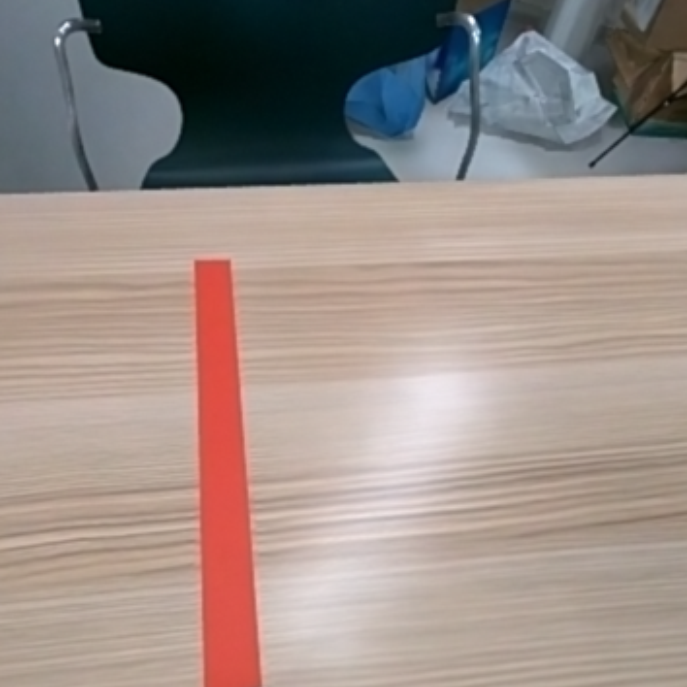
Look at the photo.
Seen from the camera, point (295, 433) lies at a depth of 9.6 in.
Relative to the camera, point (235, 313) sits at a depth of 11.4 in.
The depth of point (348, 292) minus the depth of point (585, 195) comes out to -3.3 in.
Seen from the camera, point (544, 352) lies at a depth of 11.6 in.
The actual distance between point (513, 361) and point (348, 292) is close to 3.6 in.
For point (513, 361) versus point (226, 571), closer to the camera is point (226, 571).
